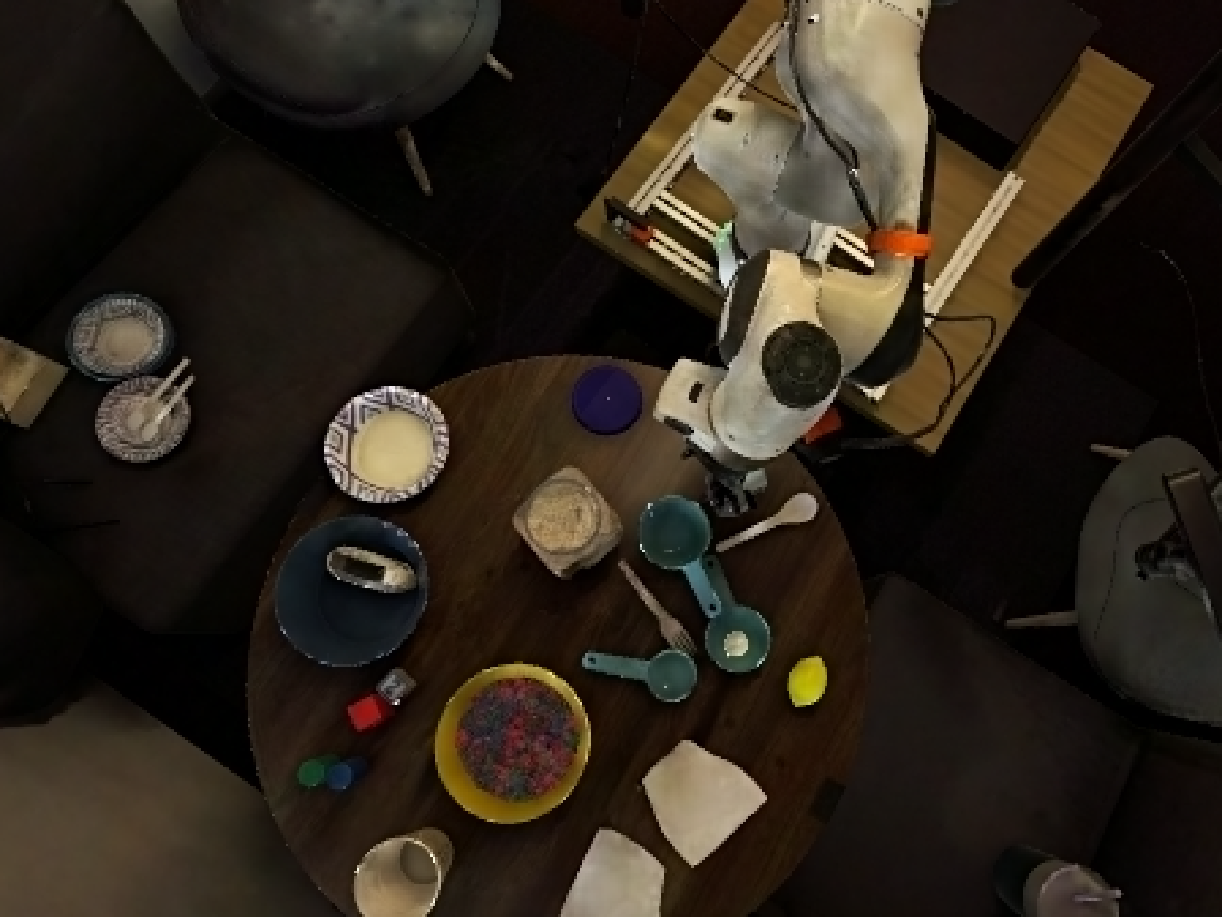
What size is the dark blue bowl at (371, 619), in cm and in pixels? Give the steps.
Actual size ≈ 17.4 cm
Opposite edges: (351, 517), (351, 665)
Size in the image = 665 − 517 = 148 px
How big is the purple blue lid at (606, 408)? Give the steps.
Actual size ≈ 9.5 cm
Opposite edges: (606, 365), (606, 435)
Size in the image = 435 − 365 = 70 px
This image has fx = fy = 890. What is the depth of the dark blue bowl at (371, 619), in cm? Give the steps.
Depth = focal length × actual size ÷ size in the image = 890 × 17.4 ÷ 148 = 104.6 cm
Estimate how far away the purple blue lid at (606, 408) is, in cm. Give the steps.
Depth = focal length × actual size ÷ size in the image = 890 × 9.5 ÷ 70 = 120.8 cm
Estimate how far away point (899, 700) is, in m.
1.837
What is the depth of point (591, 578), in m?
1.143
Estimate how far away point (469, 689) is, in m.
1.048
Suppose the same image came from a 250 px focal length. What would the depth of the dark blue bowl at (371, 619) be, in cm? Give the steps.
Depth = focal length × actual size ÷ size in the image = 250 × 17.4 ÷ 148 = 29.4 cm
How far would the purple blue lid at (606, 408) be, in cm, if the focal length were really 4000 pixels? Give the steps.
Depth = focal length × actual size ÷ size in the image = 4000 × 9.5 ÷ 70 = 542.9 cm
